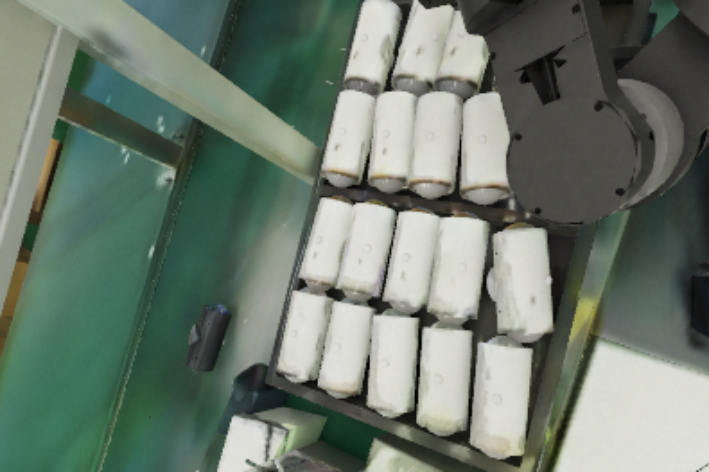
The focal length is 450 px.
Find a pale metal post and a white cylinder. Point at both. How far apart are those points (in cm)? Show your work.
Pale metal post: pixel (131, 43), depth ≈ 35.2 cm
White cylinder: pixel (336, 162), depth ≈ 54.8 cm
Gap across the image ≈ 16.2 cm
Depth gap = 54.8 − 35.2 = 19.6 cm
Total distance = √(gap across the image² + depth gap²) = √(16.2² + 19.6²) = 25.4 cm
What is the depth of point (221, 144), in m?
0.824
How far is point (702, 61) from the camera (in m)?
0.217
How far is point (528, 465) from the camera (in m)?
0.445
